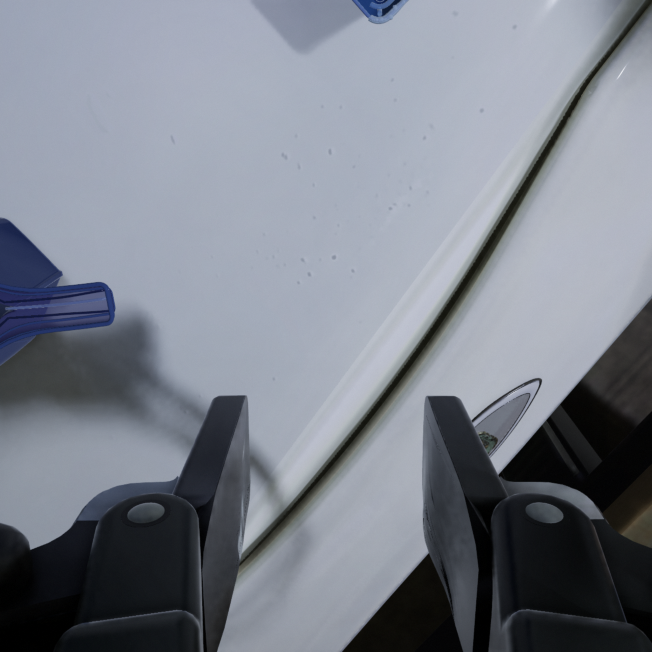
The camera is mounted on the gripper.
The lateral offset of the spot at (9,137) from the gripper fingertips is 135 mm to the left.
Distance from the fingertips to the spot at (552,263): 214 mm.
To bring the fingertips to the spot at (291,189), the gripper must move 17 mm to the left, 33 mm up and 163 mm forward.
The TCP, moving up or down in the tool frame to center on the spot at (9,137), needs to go 54 mm up.
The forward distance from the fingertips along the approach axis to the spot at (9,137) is 171 mm.
